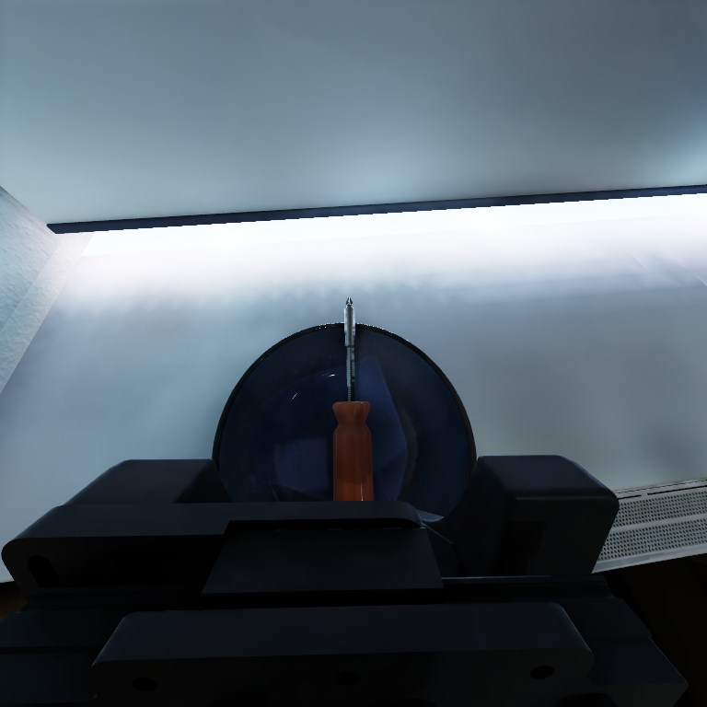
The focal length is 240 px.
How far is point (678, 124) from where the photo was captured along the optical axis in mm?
289

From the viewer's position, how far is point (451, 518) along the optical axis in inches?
2.50

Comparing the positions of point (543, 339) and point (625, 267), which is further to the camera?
point (625, 267)

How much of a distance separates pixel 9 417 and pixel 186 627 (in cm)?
38.8

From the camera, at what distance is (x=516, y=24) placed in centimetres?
20.9

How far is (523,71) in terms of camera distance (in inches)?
9.22

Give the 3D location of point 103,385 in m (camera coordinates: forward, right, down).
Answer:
(0.256, -0.264, 0.034)

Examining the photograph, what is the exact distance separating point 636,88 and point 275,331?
468 millimetres

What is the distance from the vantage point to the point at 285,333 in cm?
29.0

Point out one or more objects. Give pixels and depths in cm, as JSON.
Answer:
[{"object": "screwdriver", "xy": [353, 488], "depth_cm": 17.2}]

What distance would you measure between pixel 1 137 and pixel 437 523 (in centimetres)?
46.3

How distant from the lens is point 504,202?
343mm

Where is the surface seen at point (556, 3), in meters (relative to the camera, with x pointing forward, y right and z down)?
(0.202, 0.169, -0.292)

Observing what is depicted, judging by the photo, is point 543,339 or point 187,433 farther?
point 543,339

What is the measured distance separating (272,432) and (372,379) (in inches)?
4.10

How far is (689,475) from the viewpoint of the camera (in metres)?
0.222

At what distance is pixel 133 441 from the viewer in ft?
0.754

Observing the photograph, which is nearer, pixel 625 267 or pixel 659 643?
pixel 625 267
